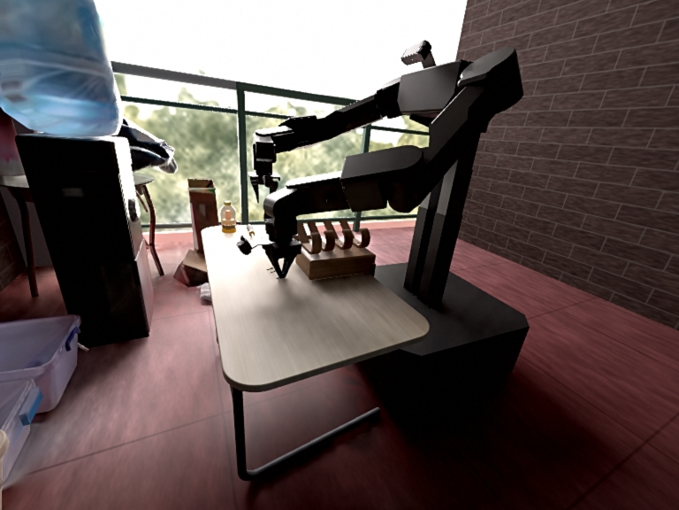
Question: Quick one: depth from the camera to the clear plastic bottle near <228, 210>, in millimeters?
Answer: The camera's distance to the clear plastic bottle near <228, 210> comes out to 1002 millimeters.

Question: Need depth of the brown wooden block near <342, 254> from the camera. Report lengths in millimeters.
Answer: The camera depth at the brown wooden block near <342, 254> is 787 millimeters.

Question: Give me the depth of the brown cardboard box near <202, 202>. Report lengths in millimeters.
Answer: From where the picture was taken, the brown cardboard box near <202, 202> is about 1704 millimeters away.

